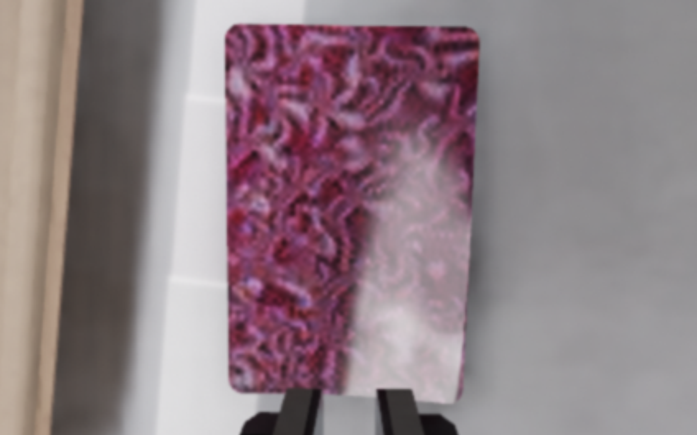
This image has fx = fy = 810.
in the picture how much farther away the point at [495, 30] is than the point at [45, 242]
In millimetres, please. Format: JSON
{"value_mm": 36}
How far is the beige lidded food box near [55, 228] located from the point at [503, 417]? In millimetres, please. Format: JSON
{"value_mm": 115}
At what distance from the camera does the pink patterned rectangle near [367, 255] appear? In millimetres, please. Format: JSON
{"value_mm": 192}
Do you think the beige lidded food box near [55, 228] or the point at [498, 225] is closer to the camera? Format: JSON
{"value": "beige lidded food box near [55, 228]"}
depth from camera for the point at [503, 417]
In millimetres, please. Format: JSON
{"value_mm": 199}
